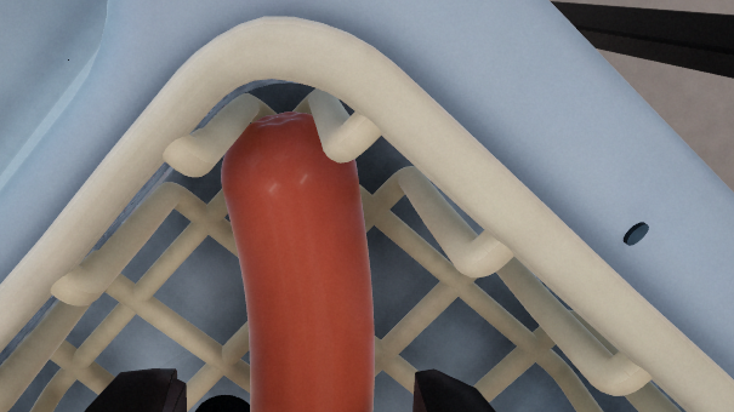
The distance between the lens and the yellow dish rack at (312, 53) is 8 cm.
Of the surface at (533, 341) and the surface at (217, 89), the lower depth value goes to the surface at (217, 89).
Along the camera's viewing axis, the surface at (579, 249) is 9 cm out.
